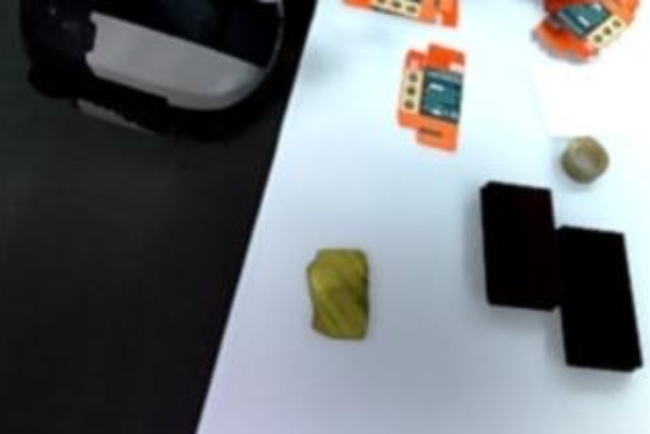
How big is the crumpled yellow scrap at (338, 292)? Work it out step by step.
Real size ≈ 19.4 cm
Endpoints: (338, 249), (338, 339)
Apparent size = 339 − 249 = 90 px
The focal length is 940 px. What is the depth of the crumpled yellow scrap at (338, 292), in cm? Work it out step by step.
Distance from the camera = focal length × real size ÷ apparent size = 940 × 19.4 ÷ 90 = 202.6 cm
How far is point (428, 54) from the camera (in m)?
2.314
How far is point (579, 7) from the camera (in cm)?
247.0
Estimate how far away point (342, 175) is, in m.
2.086
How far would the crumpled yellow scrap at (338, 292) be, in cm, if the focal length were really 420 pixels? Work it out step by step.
Distance from the camera = focal length × real size ÷ apparent size = 420 × 19.4 ÷ 90 = 90.5 cm
